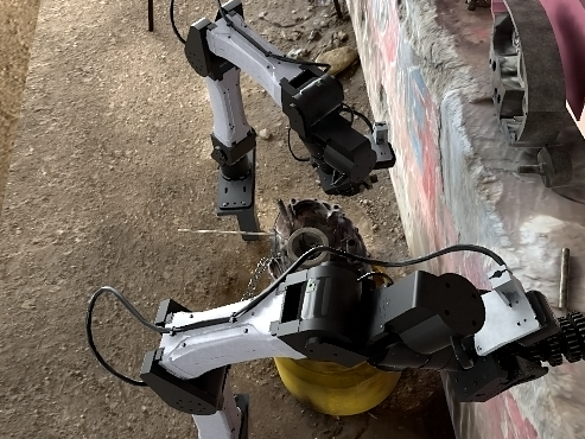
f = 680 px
1. If you measured from the camera, how much farther would the surface at (109, 409) be than the crankcase at (527, 43)?
1. 85 cm 2. 51 cm 3. 142 cm 4. 235 cm
2
2. Can you tell how far the surface at (1, 55) is from the camera?
1. 573 cm 2. 216 cm 3. 352 cm
2
3. depth from camera for the surface at (344, 27)
1. 515 cm 2. 206 cm 3. 326 cm
2
4. The surface at (507, 32) is how far from the camera?
1. 15 cm 2. 56 cm 3. 108 cm 4. 29 cm
3
5. Of the surface at (241, 173) and the surface at (294, 139), which lies nearer to the camera?
1. the surface at (241, 173) 2. the surface at (294, 139)
1
6. Distance of the surface at (48, 214) from the lens?
1. 46 cm 2. 178 cm 3. 91 cm
2
7. how far is the crankcase at (527, 43) from the surface at (241, 173) in real life
1. 39 cm 2. 68 cm
2
